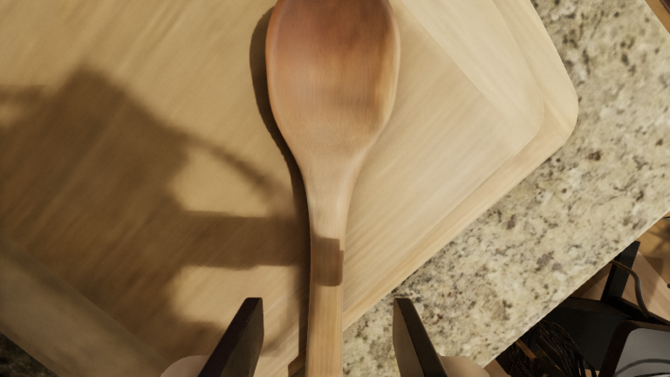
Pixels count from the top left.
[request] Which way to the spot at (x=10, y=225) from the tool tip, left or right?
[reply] Left
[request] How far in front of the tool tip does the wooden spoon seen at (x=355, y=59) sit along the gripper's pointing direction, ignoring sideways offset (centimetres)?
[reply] Approximately 3.6 cm
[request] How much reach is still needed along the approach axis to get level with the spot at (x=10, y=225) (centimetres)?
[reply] Approximately 5.1 cm
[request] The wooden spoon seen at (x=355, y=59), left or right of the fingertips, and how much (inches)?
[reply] Right by 0.5 in
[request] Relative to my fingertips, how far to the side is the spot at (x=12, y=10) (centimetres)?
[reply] Left by 18.2 cm
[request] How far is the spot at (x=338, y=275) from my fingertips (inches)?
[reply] Approximately 1.4 in
